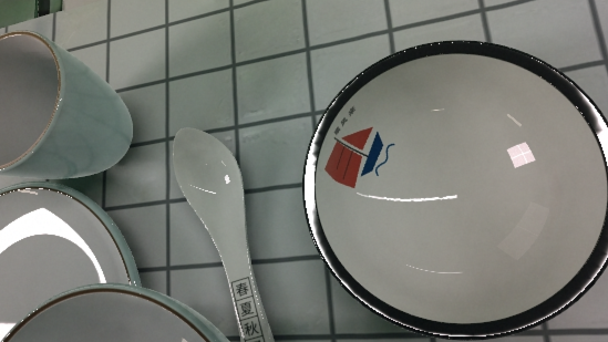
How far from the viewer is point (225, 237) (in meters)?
0.229

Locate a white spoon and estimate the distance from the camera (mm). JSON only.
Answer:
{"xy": [199, 179], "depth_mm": 237}

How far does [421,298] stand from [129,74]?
0.228 metres

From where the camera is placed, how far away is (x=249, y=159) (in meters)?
0.240

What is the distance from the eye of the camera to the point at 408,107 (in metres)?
0.196

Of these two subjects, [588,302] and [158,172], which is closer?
[588,302]

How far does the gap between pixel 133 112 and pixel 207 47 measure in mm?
65

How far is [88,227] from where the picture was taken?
248 mm

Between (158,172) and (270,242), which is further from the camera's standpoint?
(158,172)

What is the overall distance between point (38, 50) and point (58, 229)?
0.110 meters

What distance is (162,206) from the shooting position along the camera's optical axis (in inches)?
9.86

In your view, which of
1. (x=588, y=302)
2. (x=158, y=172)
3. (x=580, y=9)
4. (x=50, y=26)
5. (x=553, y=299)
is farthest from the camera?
(x=50, y=26)

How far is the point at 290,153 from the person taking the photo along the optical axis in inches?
9.19

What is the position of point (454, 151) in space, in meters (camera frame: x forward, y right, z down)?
(0.199, 0.071, -0.009)

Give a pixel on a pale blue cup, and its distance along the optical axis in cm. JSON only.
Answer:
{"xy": [26, 90], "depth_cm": 24.0}

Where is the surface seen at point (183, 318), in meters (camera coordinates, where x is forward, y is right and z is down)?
(0.134, -0.039, 0.047)

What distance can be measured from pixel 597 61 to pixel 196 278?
231 mm

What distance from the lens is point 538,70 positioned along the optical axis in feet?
0.511

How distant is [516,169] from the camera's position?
18.5cm

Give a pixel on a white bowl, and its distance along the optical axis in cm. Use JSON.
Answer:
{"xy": [459, 209], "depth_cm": 19.7}
